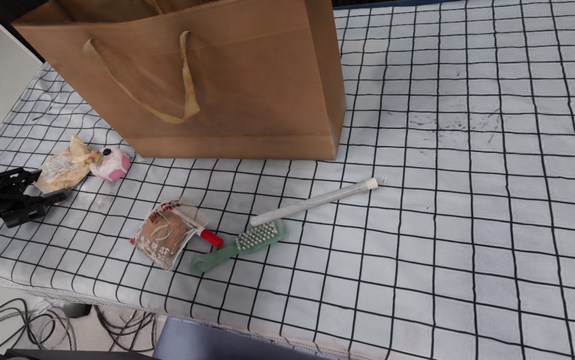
Operator: How much is the distance from the clear tube at x=330, y=197 to the pink cake at x=114, y=163?
(A) 0.671 meters (B) 0.420 meters (C) 1.070 meters
Robot: B
Operator: quick q: the pink cake at x=114, y=163 farther from cam than the clear tube at x=330, y=197?
(A) Yes (B) No
Robot: A
Operator: Would you say point x=255, y=55 or the bread at x=187, y=218 is farther from the camera?
(A) point x=255, y=55 (B) the bread at x=187, y=218
Robot: B
Operator: Camera-to-green utensil at x=261, y=241 range?
(A) 0.106 meters (B) 0.177 meters (C) 0.296 meters (D) 0.494 meters
Robot: D
Operator: depth of point x=287, y=91
(A) 0.197 meters (B) 0.090 meters (C) 0.429 meters
Robot: C
Operator: Work out how far point x=246, y=44 is from the camera's viewpoint.
(A) 1.402 meters (B) 0.720 meters (C) 2.729 meters (D) 0.370 meters
Robot: D
